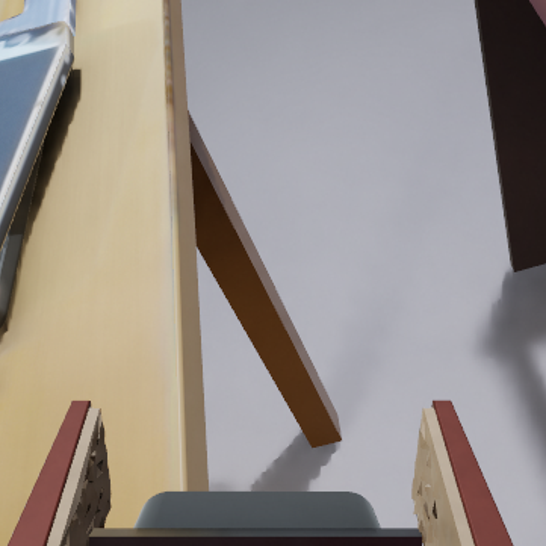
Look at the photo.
Question: Say the depth of the spot at 297,368. Reply in plain English.
Answer: Measured from the camera, the spot at 297,368 is 1020 mm away.

Question: Say the depth of the spot at 446,462. Reply in plain English.
Answer: Measured from the camera, the spot at 446,462 is 142 mm away.

Question: Say the depth of the spot at 230,508. Reply in plain English.
Answer: Measured from the camera, the spot at 230,508 is 78 mm away.

Question: Say the depth of the spot at 76,97. Reply in plain English.
Answer: Measured from the camera, the spot at 76,97 is 396 mm away.

Question: Say the depth of the spot at 192,292. Reply in plain English.
Answer: Measured from the camera, the spot at 192,292 is 312 mm away.

Question: Say the depth of the spot at 469,477. Reply in plain English.
Answer: Measured from the camera, the spot at 469,477 is 138 mm away.

